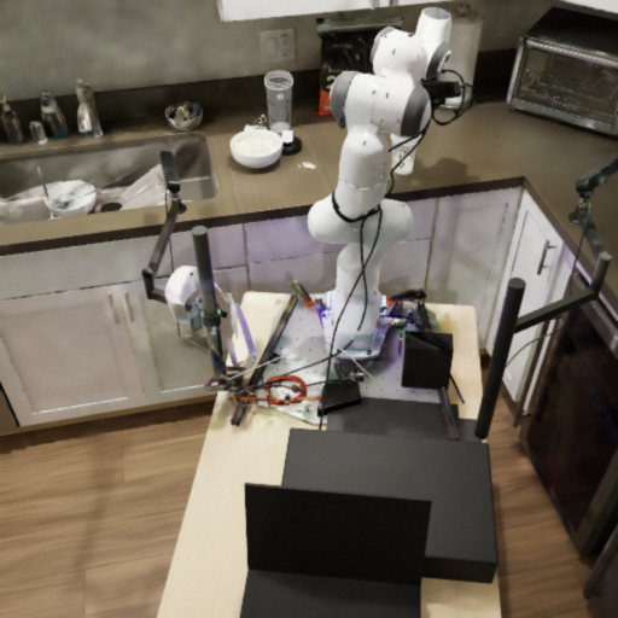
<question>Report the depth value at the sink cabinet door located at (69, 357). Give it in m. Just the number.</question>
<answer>2.47</answer>
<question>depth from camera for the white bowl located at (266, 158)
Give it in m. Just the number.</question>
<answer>2.30</answer>
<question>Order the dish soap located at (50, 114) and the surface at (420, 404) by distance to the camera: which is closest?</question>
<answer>surface at (420, 404)</answer>
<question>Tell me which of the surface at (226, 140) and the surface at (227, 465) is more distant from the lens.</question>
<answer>surface at (226, 140)</answer>
